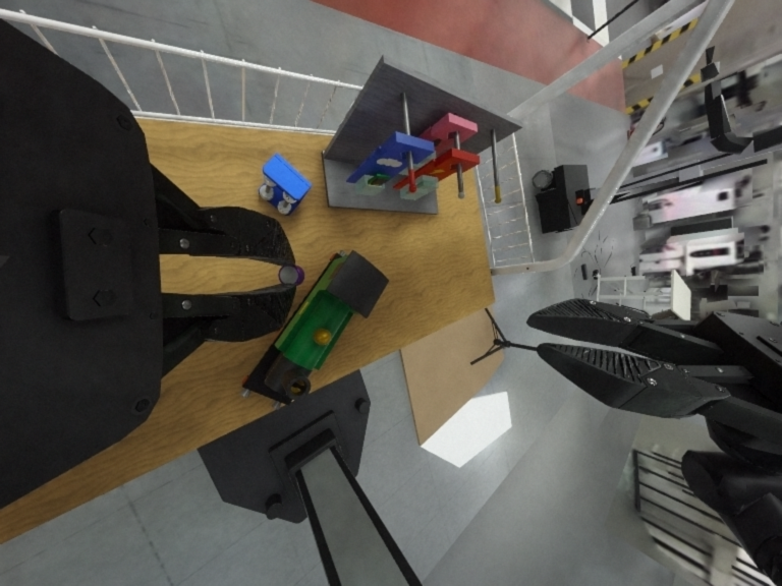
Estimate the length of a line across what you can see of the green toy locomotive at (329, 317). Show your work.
Physical size ≈ 13.6 cm
Edge pixels: (277, 392), (369, 262)
Size in the image = √((369 - 277)² + (392 - 262)²) = 159 px
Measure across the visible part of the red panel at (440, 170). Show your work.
Physical size ≈ 9.4 cm
Edge pixels: (400, 193), (470, 153)
Size in the image = √((470 - 400)² + (193 - 153)²) = 81 px
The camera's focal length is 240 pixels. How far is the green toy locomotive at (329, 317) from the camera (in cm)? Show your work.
Depth = focal length · physical size / size in the image = 240 · 13.6 / 159 = 20.5 cm
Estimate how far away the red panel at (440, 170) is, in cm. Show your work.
Depth = focal length · physical size / size in the image = 240 · 9.4 / 81 = 27.9 cm
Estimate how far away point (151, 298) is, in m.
0.06
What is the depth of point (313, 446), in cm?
85.9
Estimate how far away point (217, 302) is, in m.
0.10
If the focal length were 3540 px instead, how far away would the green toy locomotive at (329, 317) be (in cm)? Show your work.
Depth = focal length · physical size / size in the image = 3540 · 13.6 / 159 = 302.8 cm
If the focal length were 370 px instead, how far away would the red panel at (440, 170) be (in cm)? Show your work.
Depth = focal length · physical size / size in the image = 370 · 9.4 / 81 = 42.9 cm
